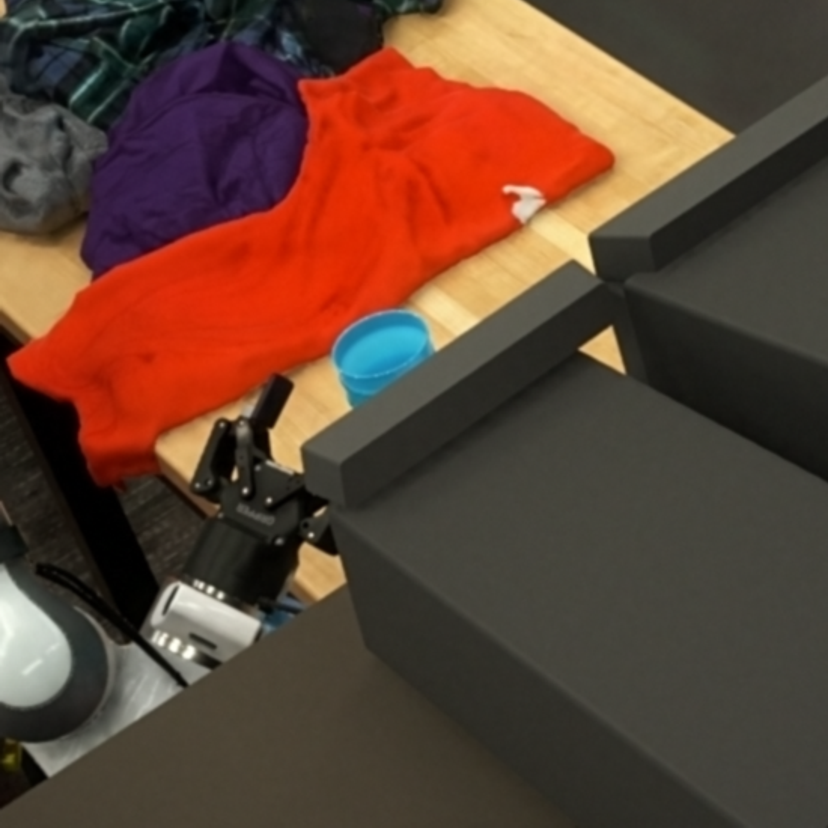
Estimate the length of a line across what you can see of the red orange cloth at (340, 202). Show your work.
Real size ≈ 51.3 cm
Opposite edges: (53, 398), (507, 89)
Apparent size = √((507 − 53)² + (398 − 89)²) = 549 px
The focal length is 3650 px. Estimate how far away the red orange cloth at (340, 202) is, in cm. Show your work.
Distance from the camera = focal length × real size ÷ apparent size = 3650 × 51.3 ÷ 549 = 341.1 cm
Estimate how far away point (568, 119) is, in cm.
343.1
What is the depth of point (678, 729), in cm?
134.8
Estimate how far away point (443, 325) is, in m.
3.23
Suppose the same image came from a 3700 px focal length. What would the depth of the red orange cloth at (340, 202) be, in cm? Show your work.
Distance from the camera = focal length × real size ÷ apparent size = 3700 × 51.3 ÷ 549 = 345.7 cm
